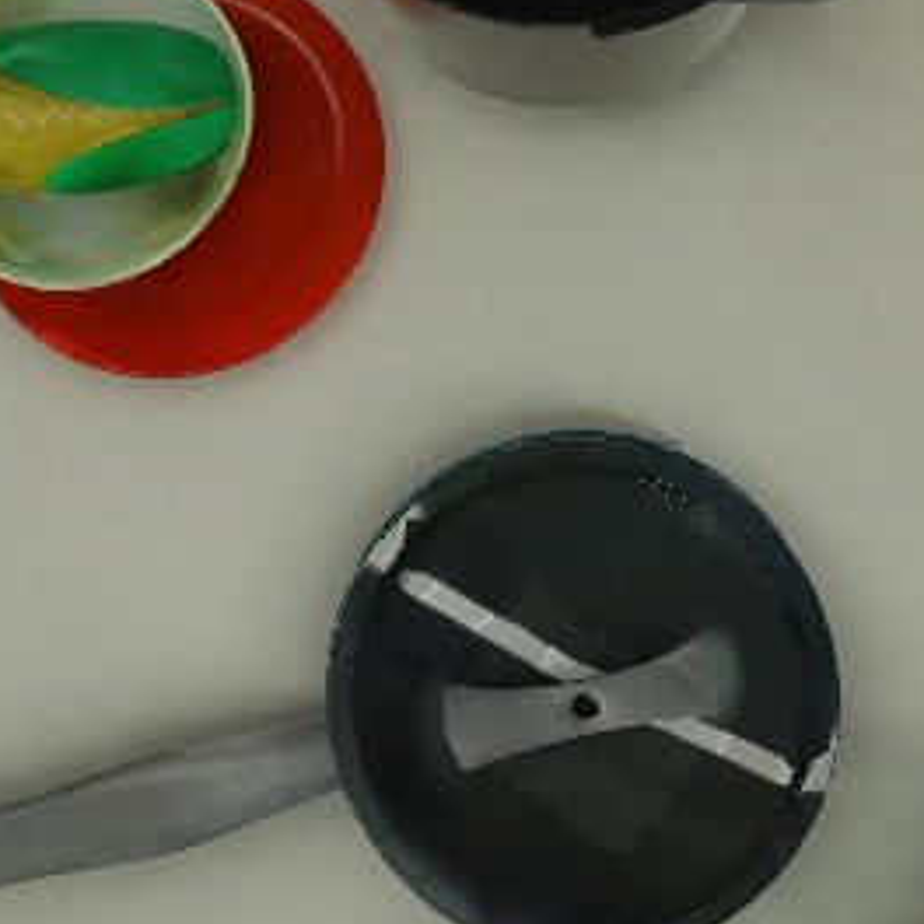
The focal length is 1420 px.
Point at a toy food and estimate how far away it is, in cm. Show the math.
Location: (131, 124)
Edges: (68, 21), (68, 195)
Apparent span = 195 - 21 = 174 px
Real span ~ 3.9 cm
Distance from the camera = focal length * real span / apparent span = 1420 * 3.9 / 174 = 31.8 cm
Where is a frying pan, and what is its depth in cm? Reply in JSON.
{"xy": [295, 771], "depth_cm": 31.7}
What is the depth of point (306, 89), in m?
0.36
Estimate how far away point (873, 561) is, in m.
0.34
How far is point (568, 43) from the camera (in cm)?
28.2
